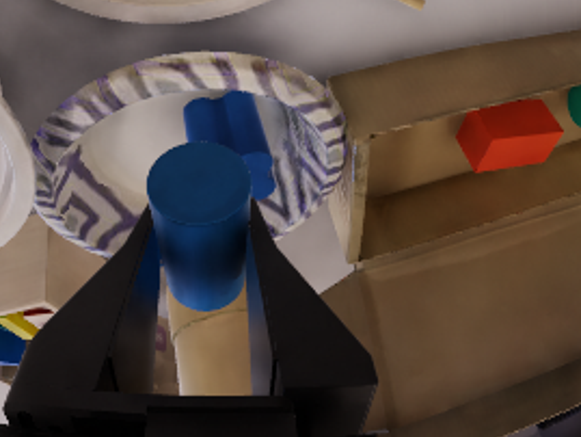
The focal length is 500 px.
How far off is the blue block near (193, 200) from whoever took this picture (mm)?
The blue block near (193, 200) is at a depth of 133 mm.
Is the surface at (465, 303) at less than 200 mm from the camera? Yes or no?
no
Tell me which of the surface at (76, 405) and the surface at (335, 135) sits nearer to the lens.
Comparing the surface at (76, 405) and the surface at (335, 135), the smaller distance from the camera belongs to the surface at (76, 405).
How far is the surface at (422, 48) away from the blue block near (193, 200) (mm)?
As the crow flies, the surface at (422, 48) to the blue block near (193, 200) is 163 mm.
